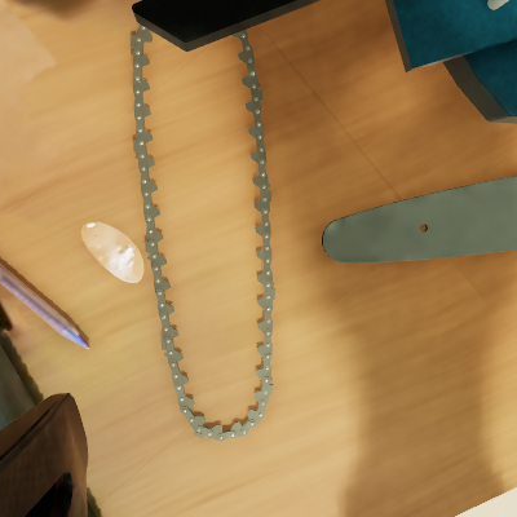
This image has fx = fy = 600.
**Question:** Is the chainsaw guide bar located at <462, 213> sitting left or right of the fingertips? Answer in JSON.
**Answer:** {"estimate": "right"}

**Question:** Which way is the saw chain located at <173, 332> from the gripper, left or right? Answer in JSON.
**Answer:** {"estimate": "left"}

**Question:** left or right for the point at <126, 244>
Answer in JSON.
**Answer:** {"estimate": "left"}

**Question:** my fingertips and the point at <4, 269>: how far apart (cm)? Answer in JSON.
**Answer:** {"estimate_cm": 25.0}

